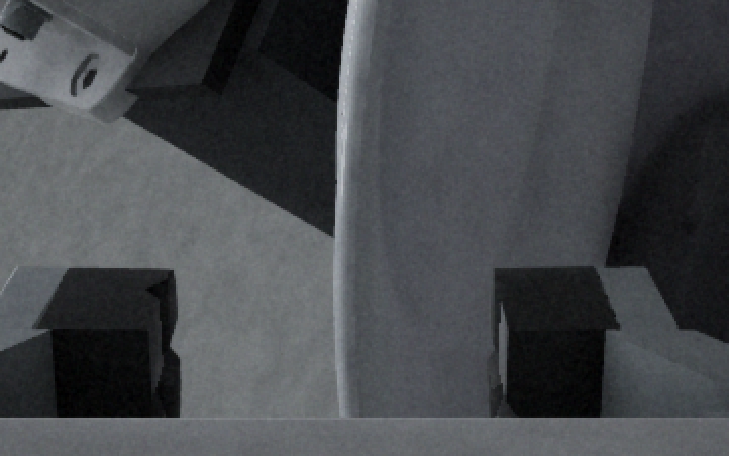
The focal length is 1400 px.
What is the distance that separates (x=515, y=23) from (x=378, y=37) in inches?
2.84

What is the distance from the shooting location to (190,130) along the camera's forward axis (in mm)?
542

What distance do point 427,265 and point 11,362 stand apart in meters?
0.115

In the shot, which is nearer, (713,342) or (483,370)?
(713,342)

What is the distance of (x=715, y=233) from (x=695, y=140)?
0.025 m

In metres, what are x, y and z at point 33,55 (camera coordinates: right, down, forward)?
(-0.124, -0.064, 0.522)

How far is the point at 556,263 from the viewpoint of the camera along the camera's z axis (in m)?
0.287

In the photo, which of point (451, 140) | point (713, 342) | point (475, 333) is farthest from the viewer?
point (475, 333)

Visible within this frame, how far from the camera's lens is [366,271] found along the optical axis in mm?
188

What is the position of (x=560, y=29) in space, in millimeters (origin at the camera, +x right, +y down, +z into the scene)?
(39, -40, 278)

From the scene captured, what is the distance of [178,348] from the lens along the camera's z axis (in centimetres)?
185.0

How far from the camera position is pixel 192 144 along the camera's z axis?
56.0 centimetres

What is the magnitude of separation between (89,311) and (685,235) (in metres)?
0.193

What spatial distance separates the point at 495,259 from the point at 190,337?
160.2 cm

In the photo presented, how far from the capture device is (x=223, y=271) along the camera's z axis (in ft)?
6.076

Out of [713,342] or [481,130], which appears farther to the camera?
[481,130]

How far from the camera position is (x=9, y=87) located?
0.535 metres

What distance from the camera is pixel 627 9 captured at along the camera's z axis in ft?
0.978

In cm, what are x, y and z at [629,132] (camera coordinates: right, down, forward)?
(5.8, -2.1, 30.7)

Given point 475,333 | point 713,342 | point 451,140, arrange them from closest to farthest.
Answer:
point 713,342 < point 451,140 < point 475,333

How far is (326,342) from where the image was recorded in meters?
1.634

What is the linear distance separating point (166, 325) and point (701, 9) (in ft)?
0.713
